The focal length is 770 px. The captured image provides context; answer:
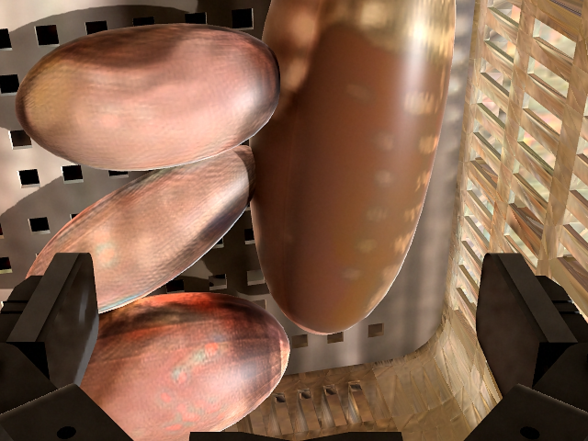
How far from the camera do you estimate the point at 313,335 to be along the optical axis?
0.400m

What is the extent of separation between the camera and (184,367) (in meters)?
0.325

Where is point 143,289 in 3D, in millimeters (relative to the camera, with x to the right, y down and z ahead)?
(-62, 29, 315)

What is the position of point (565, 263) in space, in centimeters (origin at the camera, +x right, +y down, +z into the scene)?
(9.8, 1.5, 27.9)

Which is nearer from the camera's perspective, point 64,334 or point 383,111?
point 64,334

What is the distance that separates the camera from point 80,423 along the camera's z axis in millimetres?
103

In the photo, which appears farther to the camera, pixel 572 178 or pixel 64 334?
pixel 572 178

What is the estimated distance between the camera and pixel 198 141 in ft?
0.915

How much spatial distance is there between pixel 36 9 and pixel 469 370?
25.7 cm

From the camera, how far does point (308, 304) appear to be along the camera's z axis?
32.3 cm

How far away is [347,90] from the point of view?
270 millimetres

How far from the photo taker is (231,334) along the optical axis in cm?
33.5

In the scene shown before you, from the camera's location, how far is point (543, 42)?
275 mm

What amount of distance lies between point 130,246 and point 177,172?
0.116 feet

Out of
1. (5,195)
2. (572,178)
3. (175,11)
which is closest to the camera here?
(572,178)

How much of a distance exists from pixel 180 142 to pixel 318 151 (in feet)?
0.166

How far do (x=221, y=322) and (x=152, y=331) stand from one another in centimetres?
3.0
